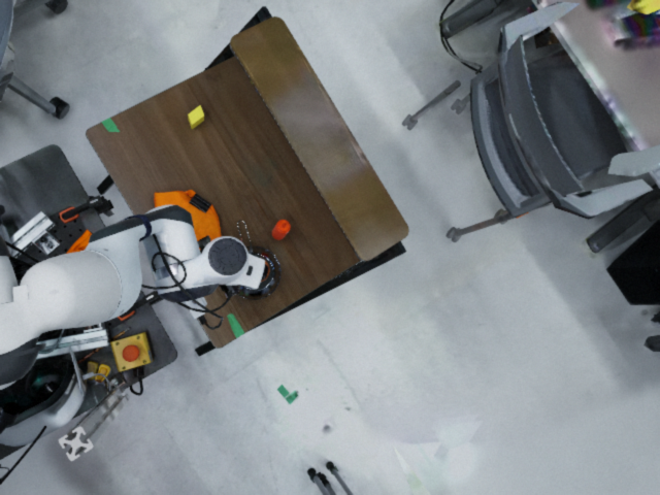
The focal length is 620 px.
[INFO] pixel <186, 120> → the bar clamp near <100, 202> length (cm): 30
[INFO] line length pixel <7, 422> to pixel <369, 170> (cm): 94
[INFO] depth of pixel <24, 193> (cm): 147
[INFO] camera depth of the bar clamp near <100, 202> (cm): 147
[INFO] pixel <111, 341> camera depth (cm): 143
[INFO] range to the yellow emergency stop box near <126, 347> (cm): 139
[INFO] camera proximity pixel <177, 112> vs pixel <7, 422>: pixel <7, 422>
